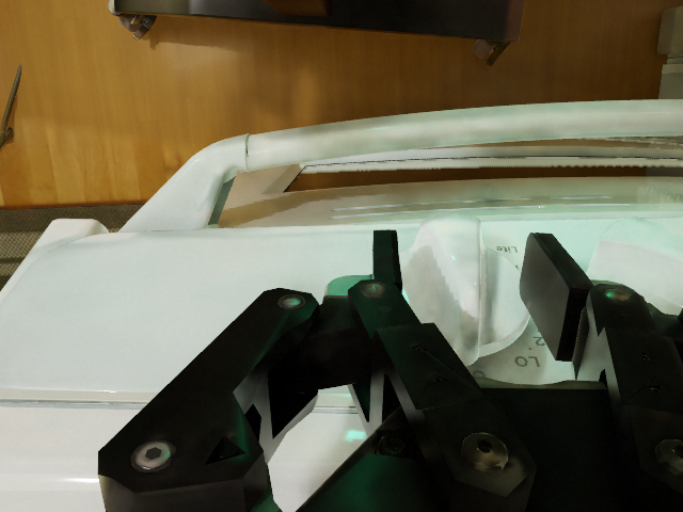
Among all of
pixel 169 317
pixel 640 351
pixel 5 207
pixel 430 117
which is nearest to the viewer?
pixel 640 351

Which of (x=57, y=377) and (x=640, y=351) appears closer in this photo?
(x=640, y=351)

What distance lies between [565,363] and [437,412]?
11.4 centimetres

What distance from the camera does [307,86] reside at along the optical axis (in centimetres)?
99.9

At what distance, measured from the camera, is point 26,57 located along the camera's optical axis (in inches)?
39.69

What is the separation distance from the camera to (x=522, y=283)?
0.167m

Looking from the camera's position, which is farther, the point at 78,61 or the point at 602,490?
the point at 78,61

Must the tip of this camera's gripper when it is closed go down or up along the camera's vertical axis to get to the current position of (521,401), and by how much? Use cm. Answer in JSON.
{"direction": "down", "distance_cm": 2.4}

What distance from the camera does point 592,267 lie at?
187 mm

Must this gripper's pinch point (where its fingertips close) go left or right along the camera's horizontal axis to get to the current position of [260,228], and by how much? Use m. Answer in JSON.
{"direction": "left", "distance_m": 0.072}

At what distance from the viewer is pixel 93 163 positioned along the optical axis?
41.69 inches

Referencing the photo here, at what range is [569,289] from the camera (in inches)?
5.15

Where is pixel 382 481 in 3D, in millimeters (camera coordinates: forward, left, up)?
(77, -6, -32)

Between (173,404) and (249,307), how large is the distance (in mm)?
32

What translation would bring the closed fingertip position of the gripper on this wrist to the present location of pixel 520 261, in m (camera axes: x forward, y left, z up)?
(0.046, -0.035, -0.001)

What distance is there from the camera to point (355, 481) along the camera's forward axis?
7.7 cm

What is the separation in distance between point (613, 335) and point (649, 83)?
1056 mm

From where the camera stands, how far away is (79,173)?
1.066m

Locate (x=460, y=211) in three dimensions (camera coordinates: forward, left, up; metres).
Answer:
(0.279, -0.062, 0.023)

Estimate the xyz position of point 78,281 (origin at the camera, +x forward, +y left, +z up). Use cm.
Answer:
(21.1, 10.3, -1.0)

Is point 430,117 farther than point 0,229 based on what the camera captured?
No

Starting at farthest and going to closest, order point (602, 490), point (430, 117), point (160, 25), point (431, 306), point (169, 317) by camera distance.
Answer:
point (160, 25)
point (430, 117)
point (169, 317)
point (431, 306)
point (602, 490)

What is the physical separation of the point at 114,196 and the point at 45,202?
145mm

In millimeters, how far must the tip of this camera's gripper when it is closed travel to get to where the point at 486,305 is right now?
18

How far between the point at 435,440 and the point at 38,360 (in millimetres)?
157

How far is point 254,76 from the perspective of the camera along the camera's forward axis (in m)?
0.998

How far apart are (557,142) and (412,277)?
0.501 meters
